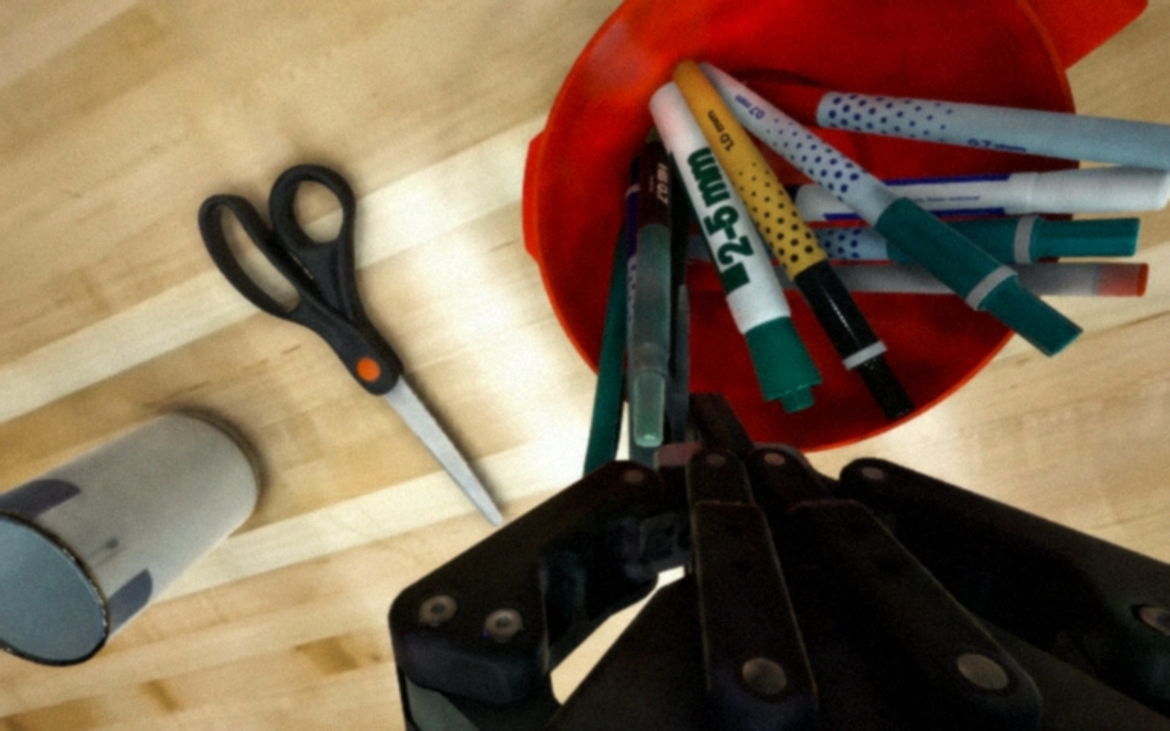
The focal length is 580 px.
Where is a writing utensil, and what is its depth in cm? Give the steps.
Location: (652, 180)
Endpoints: (635, 285), (691, 286)
Size in the image = √((691 − 635)² + (286 − 285)²) = 56 px
Physical size ≈ 1.7 cm
Depth = focal length × physical size / size in the image = 580 × 1.7 / 56 = 17.6 cm
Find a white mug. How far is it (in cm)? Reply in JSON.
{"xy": [69, 545], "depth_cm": 21.1}
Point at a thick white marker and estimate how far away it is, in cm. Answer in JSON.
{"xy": [715, 192], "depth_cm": 18.9}
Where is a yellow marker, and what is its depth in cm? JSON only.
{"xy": [765, 191], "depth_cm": 17.7}
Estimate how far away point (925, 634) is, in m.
0.072
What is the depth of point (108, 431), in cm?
31.3
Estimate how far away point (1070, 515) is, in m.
0.253
